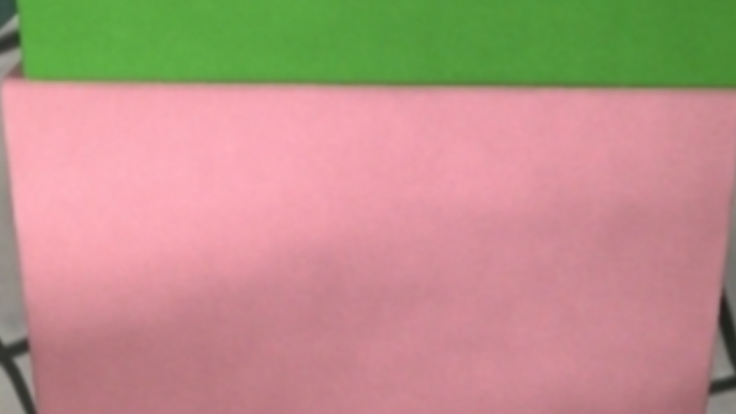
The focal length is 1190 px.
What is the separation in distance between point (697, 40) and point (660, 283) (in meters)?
0.024

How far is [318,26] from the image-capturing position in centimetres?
10.6

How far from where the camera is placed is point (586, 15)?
0.105 meters

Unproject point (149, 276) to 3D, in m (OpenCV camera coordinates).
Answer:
(-0.021, 0.007, 0.115)

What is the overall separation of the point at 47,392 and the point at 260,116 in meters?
0.037

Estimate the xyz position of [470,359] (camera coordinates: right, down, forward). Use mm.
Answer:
(10, 15, 119)

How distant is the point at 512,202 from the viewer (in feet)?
0.369

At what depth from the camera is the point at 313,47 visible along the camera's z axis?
0.349 feet

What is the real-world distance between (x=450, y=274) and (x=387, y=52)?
23 mm

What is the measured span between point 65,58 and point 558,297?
0.052 meters

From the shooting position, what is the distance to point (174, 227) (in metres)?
0.113

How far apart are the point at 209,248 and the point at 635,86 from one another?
0.043 m

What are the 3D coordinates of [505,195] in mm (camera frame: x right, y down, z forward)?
(13, -1, 112)

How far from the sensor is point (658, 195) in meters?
0.112

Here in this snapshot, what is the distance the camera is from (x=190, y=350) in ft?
0.389

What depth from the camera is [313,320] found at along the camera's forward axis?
0.385ft

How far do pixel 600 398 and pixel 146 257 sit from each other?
47 mm

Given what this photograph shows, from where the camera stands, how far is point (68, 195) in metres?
0.112
